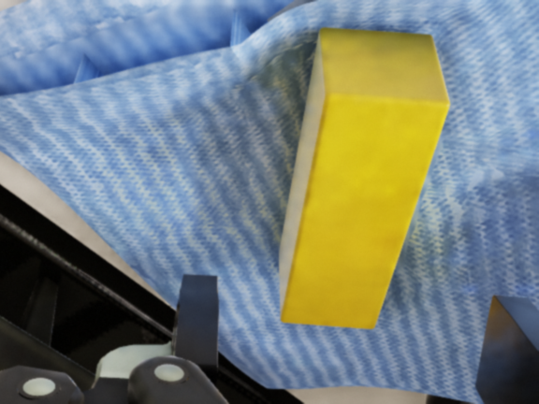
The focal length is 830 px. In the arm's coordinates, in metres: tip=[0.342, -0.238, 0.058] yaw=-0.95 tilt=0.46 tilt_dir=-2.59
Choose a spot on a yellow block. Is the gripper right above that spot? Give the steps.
Yellow block: pixel (357, 129)
Spot straight below the gripper: (337, 192)
Gap right in the image ≈ 0.002 m
Gap up in the image ≈ 0.020 m
Image right, in the arm's axes = (cos(yaw), sin(yaw)) = (cos(-0.95), sin(-0.95)) = (0.582, -0.813)
Image up, in the arm's axes = (-sin(yaw), cos(yaw)) = (0.813, 0.582)
Move = gap right · image right + gap up · image up = 0.002 · (0.582, -0.813) + 0.020 · (0.813, 0.582) = (0.017, 0.010) m
Goal = tip + move = (0.342, -0.238) + (0.017, 0.010) = (0.359, -0.228) m
Distance to move = √(0.017² + 0.010²) = 0.01972 m
Lined up (within 0.02 m)? 0.01972 < 0.02, so yes
